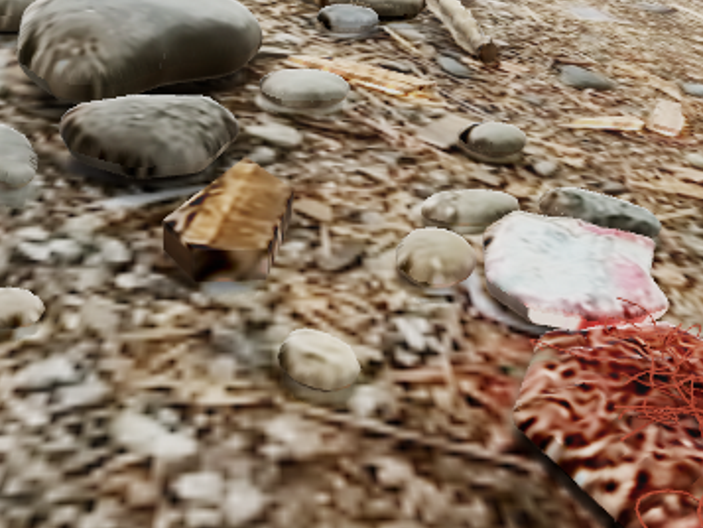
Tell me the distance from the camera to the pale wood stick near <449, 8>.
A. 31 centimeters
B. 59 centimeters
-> B
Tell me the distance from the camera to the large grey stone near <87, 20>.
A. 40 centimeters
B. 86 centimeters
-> A
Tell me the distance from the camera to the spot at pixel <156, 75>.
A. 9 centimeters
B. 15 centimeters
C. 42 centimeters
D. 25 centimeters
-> C
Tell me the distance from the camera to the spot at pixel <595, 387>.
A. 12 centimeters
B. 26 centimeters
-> B
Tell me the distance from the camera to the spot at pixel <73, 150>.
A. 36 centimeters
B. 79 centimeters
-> A
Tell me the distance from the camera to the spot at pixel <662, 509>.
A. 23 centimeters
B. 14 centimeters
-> A
